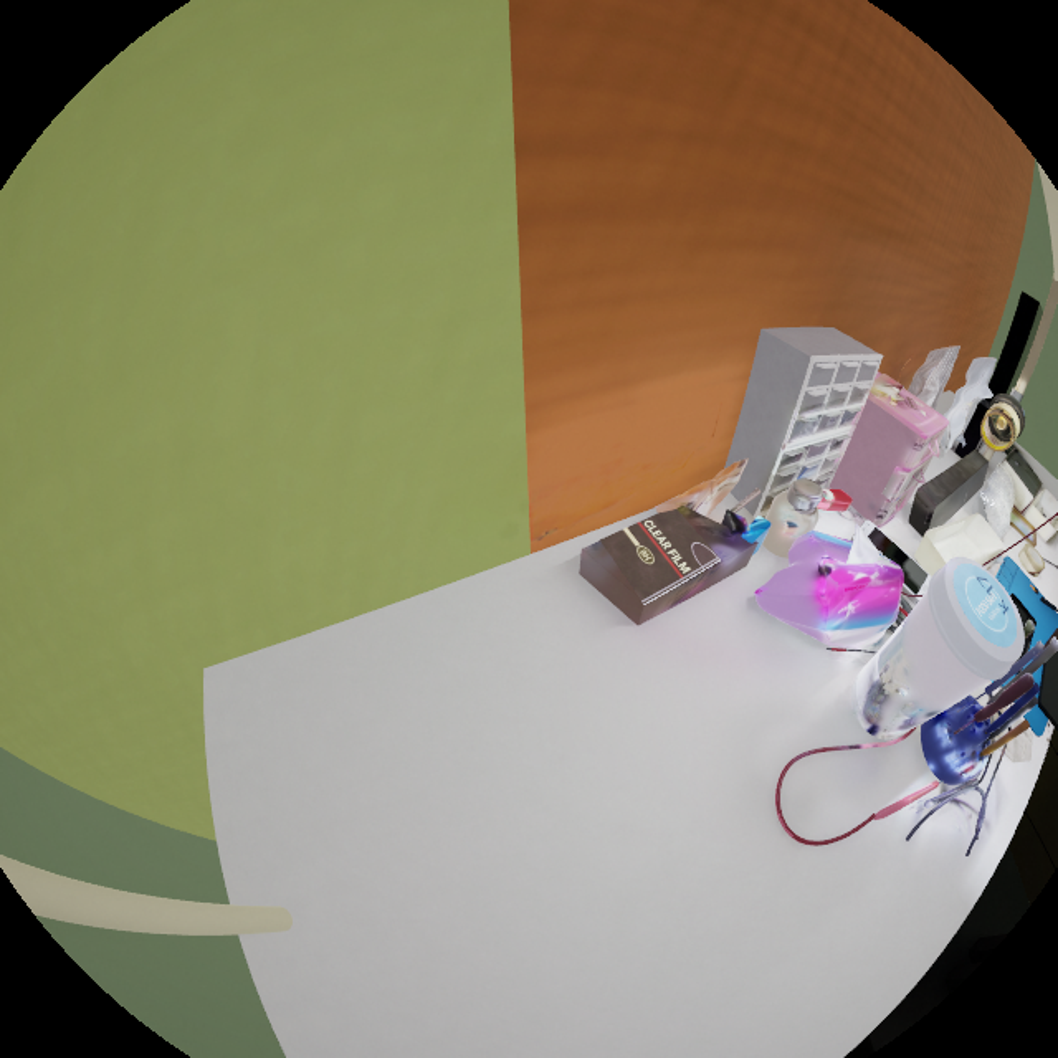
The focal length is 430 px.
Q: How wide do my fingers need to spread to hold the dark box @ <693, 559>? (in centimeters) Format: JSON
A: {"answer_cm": 9.6}
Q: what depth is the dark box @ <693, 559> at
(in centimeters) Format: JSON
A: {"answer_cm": 40.7}
